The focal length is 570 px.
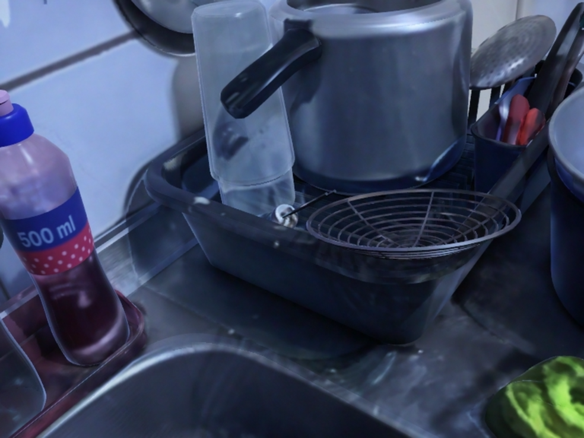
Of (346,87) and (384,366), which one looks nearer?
(384,366)

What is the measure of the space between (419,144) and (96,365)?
347 mm

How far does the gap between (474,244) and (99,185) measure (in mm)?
338

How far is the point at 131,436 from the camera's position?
474 mm

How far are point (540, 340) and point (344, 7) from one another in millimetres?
415

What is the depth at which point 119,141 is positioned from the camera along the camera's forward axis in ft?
1.67

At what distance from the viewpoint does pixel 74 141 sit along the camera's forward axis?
474mm

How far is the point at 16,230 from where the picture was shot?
38.0cm

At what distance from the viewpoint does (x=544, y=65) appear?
586 millimetres

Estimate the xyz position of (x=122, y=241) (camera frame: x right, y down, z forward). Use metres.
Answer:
(-0.158, 0.021, 0.528)

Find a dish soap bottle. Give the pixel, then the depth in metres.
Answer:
(78, 326), 0.434 metres

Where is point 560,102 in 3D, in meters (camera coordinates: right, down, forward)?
(0.266, -0.116, 0.565)

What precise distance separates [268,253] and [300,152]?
150 millimetres

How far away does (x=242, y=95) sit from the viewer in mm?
458

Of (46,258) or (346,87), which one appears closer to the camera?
(46,258)

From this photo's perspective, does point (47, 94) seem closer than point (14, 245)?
No

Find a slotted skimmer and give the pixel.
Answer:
[522,36]

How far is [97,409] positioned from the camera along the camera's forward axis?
44.5 centimetres

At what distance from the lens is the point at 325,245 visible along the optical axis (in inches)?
15.30
